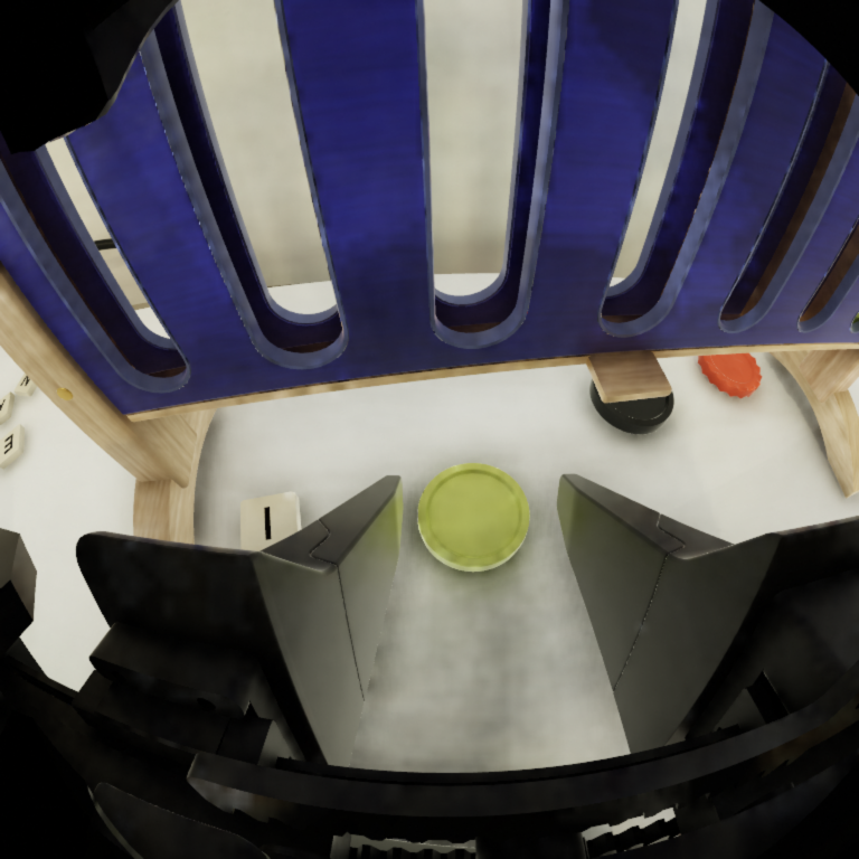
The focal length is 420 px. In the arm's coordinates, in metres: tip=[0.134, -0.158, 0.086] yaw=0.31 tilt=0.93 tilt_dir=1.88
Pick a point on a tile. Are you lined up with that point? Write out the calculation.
Tile: at (11, 440)
Spot straight below the gripper: (478, 508)
Offset right in the picture: about -0.230 m
Offset up in the picture: about 0.024 m
Picture right, in the arm's axes = (cos(yaw), sin(yaw)) = (cos(0.31), sin(0.31)) = (0.952, 0.305)
Picture up, in the arm's axes = (-sin(yaw), cos(yaw)) = (-0.305, 0.952)
Move = offset right * picture right + offset up * picture up = -0.230 * (0.952, 0.305) + 0.024 * (-0.305, 0.952) = (-0.226, -0.047) m
Target = tip + move = (0.134, -0.158) + (-0.226, -0.047) = (-0.092, -0.205) m
Length of the move = sqrt((-0.226)^2 + (-0.047)^2) = 0.231 m
Lined up (within 0.02 m)? 0.231 >= 0.02, so no
